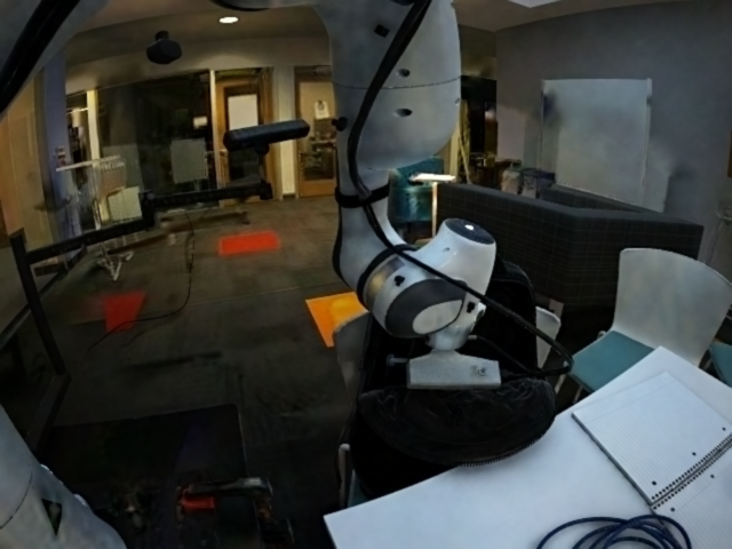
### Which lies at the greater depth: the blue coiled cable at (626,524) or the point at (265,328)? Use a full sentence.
Out of the blue coiled cable at (626,524) and the point at (265,328), the one further from the camera is the point at (265,328).

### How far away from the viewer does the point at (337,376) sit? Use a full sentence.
Along the camera's viewing axis, the point at (337,376) is 173.3 cm out.

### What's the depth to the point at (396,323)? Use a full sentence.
The point at (396,323) has a depth from the camera of 41.4 cm.

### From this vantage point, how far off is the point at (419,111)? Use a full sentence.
The z-distance from the camera to the point at (419,111) is 25.9 cm.

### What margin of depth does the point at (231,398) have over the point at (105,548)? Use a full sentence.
The distance from the camera to the point at (231,398) exceeds that to the point at (105,548) by 136.5 cm.

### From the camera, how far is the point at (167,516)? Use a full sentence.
The photo places the point at (167,516) at a depth of 29.7 cm.

